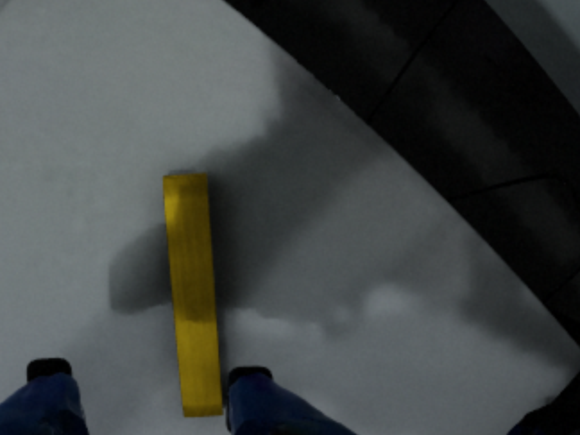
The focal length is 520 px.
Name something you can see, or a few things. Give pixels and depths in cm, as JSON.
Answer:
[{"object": "bar", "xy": [188, 260], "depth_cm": 14.9}]

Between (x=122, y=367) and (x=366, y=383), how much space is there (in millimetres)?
83

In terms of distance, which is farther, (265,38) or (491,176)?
(491,176)

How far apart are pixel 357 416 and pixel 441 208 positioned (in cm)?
7.8

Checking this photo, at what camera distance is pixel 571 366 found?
191mm

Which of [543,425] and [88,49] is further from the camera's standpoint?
[543,425]

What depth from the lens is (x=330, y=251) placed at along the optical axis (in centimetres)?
16.4

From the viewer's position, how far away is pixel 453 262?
0.17 meters

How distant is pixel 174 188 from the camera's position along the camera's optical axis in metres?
0.15

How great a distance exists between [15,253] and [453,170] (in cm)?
91.0

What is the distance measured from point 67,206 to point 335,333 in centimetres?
9.6

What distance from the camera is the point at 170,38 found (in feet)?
0.48

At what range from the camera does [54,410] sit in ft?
0.29

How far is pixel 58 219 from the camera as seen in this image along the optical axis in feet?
0.49

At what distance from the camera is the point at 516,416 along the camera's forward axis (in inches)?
7.49

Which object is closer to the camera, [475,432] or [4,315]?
[4,315]

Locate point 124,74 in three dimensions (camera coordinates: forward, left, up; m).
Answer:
(0.145, 0.049, 0.043)

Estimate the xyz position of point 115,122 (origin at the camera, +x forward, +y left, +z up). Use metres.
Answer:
(0.147, 0.052, 0.028)
